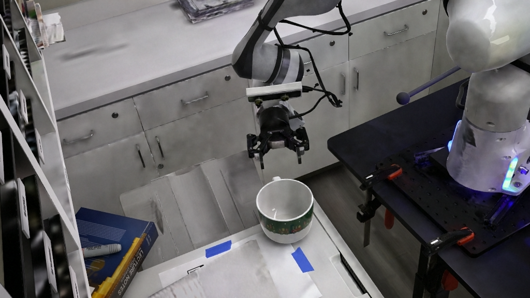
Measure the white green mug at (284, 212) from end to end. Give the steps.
Real size ~ 13.8 cm
Opposite edges: (284, 179), (284, 243)
Size in the image = 243 - 179 = 64 px
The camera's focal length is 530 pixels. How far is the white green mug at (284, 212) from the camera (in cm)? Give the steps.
Depth = focal length * real size / size in the image = 530 * 13.8 / 64 = 114.3 cm
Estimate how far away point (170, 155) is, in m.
2.148
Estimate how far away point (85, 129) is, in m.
1.919
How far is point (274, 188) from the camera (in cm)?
115.0
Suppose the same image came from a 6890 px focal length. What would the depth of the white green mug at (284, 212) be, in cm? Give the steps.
Depth = focal length * real size / size in the image = 6890 * 13.8 / 64 = 1485.7 cm
